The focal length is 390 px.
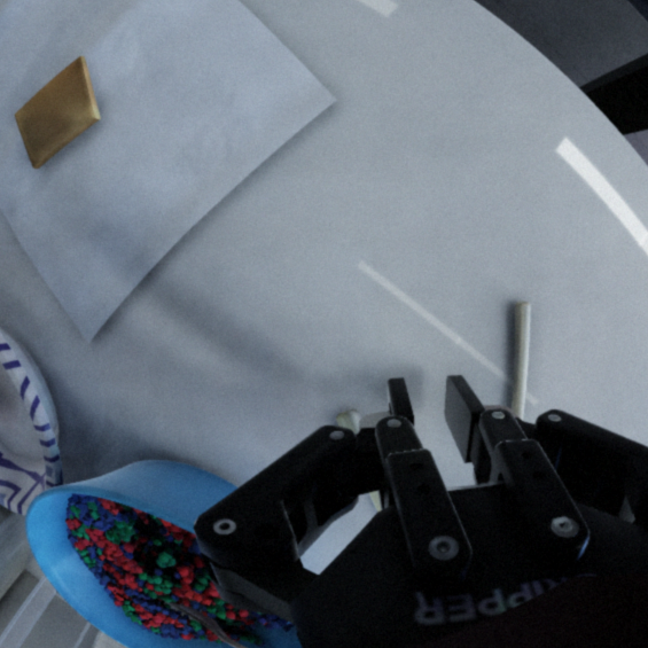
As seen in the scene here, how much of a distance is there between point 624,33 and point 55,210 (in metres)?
1.55

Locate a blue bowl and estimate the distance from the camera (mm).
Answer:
(145,479), 160 mm

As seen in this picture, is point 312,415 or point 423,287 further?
point 312,415

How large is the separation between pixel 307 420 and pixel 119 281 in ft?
0.38

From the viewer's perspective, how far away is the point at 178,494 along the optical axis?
0.15m

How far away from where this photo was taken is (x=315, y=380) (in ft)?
0.59

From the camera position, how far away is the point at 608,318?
160 mm

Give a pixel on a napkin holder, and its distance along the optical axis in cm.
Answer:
(0,540), 19.0 cm

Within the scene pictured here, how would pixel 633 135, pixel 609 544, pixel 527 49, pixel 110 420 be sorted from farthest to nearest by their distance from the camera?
pixel 633 135, pixel 110 420, pixel 527 49, pixel 609 544

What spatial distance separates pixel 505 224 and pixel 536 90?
6.9 centimetres

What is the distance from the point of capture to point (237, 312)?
0.573 feet

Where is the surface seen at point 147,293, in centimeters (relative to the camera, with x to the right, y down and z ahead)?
(-8.7, -1.5, 17.6)

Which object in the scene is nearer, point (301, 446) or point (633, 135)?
point (301, 446)

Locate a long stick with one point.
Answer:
(520, 353)

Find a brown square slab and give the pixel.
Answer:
(47, 115)

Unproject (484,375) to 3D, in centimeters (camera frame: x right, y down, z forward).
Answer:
(7.7, 2.5, 17.3)

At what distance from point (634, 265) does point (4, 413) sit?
408mm

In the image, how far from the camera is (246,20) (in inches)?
5.36

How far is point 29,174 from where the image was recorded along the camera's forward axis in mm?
161

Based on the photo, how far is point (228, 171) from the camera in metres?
0.16

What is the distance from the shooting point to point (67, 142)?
0.15 m

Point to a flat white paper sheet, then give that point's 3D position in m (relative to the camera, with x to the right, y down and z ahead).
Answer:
(205,112), at (-0.055, -0.093, 0.150)
